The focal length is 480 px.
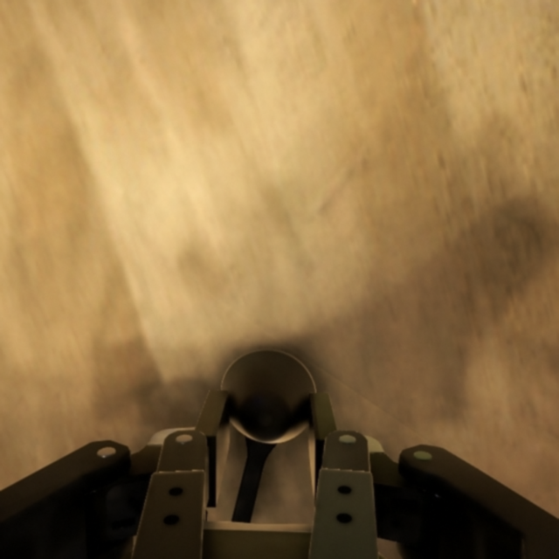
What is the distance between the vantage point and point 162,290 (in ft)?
0.590

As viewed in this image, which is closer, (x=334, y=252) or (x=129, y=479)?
(x=129, y=479)

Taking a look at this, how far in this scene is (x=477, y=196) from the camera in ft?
0.568

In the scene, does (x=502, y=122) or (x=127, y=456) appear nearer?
(x=127, y=456)

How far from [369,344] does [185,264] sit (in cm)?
7.5

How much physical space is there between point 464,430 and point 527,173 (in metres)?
0.098

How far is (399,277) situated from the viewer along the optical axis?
0.178 m

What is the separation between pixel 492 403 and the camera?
184 mm

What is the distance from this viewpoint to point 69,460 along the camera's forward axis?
11.5 centimetres

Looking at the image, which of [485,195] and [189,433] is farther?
[485,195]

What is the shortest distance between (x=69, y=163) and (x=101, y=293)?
0.048 metres

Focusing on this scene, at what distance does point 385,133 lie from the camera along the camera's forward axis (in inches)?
6.71

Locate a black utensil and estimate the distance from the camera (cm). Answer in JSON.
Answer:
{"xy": [260, 400], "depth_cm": 14.8}

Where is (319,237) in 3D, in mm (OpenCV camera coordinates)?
(14, -15, 176)

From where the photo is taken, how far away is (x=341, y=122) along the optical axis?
0.559 feet

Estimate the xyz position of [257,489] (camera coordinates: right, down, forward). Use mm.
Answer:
(-8, 75, 174)

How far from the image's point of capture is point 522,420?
0.185 metres

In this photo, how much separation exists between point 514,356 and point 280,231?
99 millimetres
